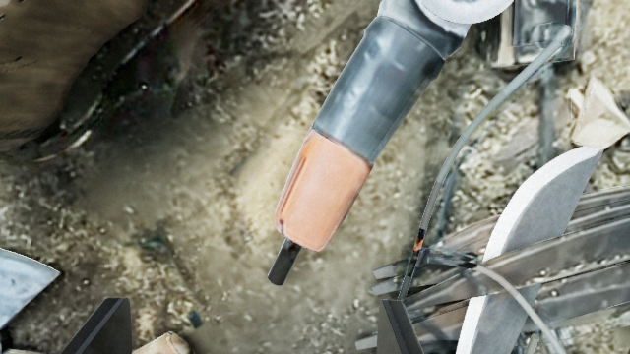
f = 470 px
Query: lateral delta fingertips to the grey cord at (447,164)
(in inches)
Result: Right by 5.0 inches.
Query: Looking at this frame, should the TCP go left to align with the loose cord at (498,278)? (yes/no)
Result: No.
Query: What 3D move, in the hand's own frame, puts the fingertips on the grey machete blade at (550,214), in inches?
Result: Right by 8.9 inches / down by 1.4 inches / forward by 8.9 inches.
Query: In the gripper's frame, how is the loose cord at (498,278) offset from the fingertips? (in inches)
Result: Right by 6.8 inches / down by 3.1 inches / forward by 7.7 inches.
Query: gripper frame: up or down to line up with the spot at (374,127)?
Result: Up.
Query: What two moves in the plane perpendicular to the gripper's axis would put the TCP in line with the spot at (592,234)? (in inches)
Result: Right by 10.3 inches / down by 2.0 inches.
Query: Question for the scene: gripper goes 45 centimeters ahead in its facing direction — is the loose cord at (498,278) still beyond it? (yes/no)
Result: No.
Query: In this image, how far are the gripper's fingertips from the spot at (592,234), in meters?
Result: 0.345 meters.
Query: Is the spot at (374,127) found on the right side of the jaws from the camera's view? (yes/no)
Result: Yes.
